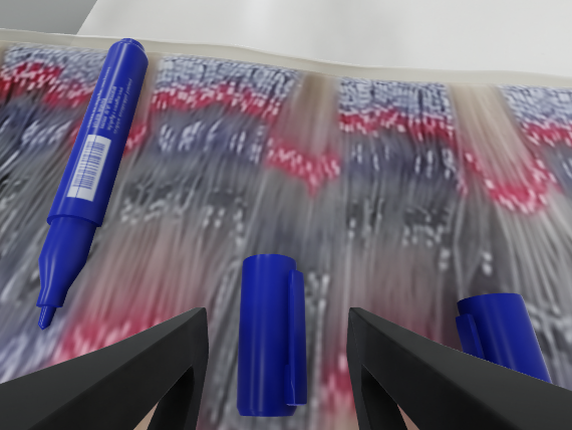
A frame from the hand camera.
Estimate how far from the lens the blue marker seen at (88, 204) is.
about 10.7 cm
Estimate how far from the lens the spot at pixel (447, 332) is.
about 10.1 cm
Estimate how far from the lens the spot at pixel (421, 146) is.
about 13.8 cm
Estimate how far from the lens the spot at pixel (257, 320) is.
about 8.9 cm
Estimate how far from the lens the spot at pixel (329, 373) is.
about 9.5 cm
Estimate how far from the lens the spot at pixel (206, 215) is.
about 11.4 cm
